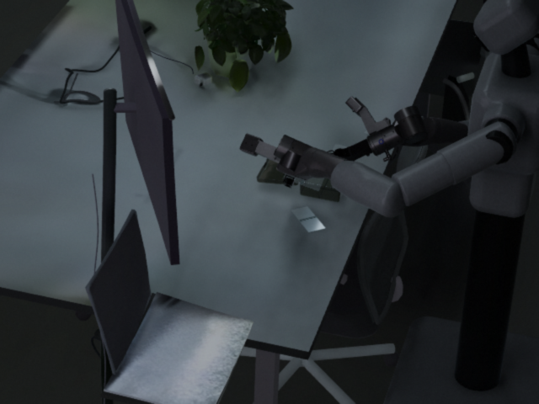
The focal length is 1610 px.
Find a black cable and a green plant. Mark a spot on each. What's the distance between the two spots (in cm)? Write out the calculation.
Black cable: at (63, 101), depth ≈ 472.9 cm
Green plant: at (229, 42), depth ≈ 474.3 cm
Offset in the image plane ≈ 51.6 cm
Depth offset = 474.3 - 472.9 = 1.4 cm
Total distance = sqrt(offset in the image plane^2 + depth offset^2) = sqrt(51.6^2 + 1.4^2) = 51.6 cm
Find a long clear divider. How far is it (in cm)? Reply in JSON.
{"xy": [308, 221], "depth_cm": 427.0}
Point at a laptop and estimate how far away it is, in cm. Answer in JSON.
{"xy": [164, 346], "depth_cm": 364.6}
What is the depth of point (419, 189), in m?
3.78
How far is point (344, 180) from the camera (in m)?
3.85
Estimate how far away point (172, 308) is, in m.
3.77
